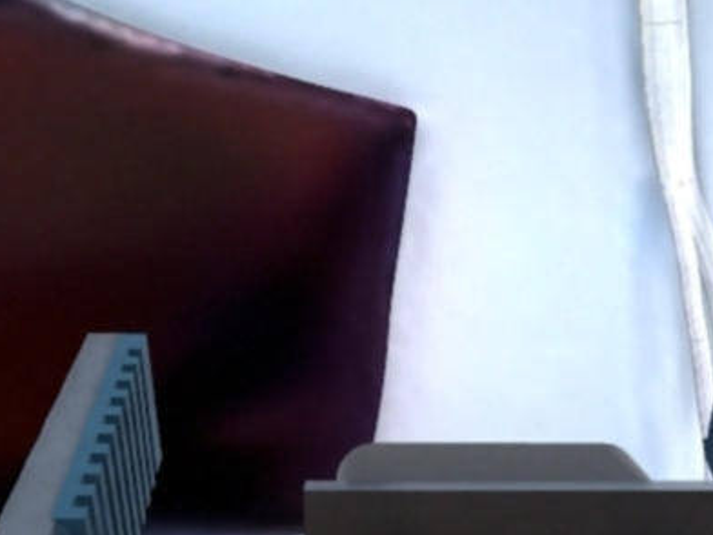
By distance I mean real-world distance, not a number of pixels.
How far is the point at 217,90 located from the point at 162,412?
0.074 metres

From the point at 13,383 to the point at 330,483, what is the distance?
18.3cm

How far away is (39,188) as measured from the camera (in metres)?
0.233

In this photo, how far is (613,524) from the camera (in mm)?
67

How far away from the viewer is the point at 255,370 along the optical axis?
0.243m

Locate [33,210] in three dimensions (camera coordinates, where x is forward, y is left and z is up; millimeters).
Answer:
(233, 71, 13)

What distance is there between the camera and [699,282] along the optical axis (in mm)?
243

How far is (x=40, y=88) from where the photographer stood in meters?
0.235

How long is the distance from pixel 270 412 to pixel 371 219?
50 millimetres

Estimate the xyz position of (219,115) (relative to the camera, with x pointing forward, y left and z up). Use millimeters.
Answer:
(237, 31, 34)

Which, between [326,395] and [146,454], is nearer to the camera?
[146,454]

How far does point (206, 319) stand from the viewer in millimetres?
239

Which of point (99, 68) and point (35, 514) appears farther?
point (99, 68)

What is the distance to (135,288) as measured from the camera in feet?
0.774

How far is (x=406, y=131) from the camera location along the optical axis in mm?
240

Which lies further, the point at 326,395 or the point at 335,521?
the point at 326,395

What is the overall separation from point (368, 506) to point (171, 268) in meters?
0.175
